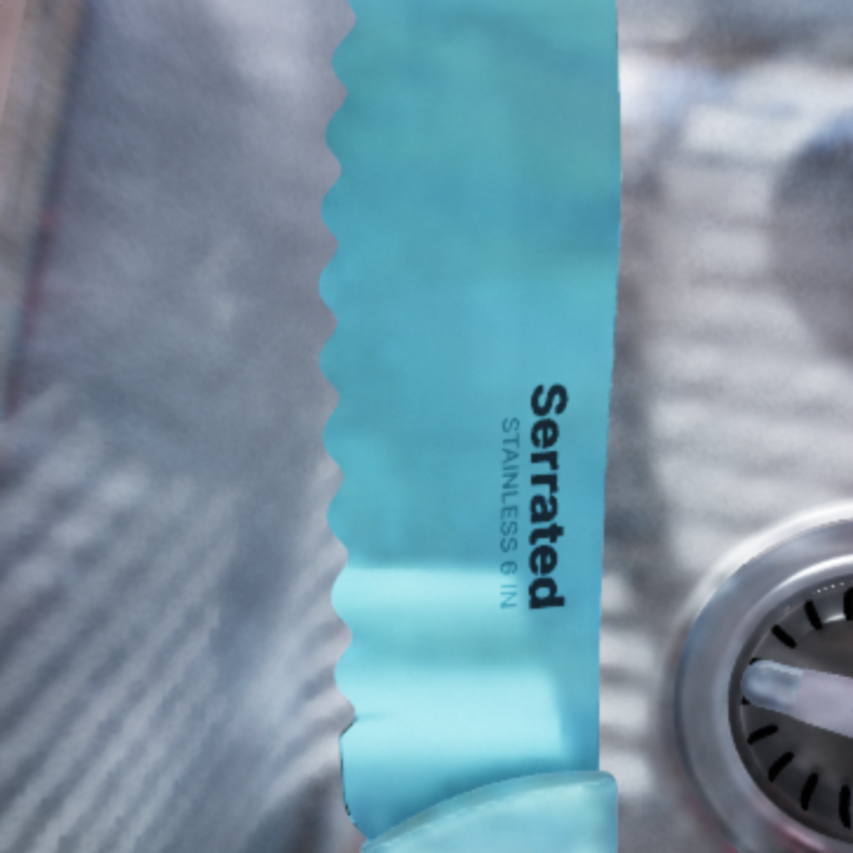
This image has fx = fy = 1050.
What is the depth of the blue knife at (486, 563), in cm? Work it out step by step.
Real size ≈ 3.3 cm
Edges: (345, 565), (601, 562)
Apparent size = √((601 − 345)² + (565 − 562)²) = 256 px
Distance = focal length × real size / apparent size = 1050 × 3.3 / 256 = 13.5 cm
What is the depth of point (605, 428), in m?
0.138
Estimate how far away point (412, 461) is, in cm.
13.8
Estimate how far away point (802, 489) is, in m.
0.301
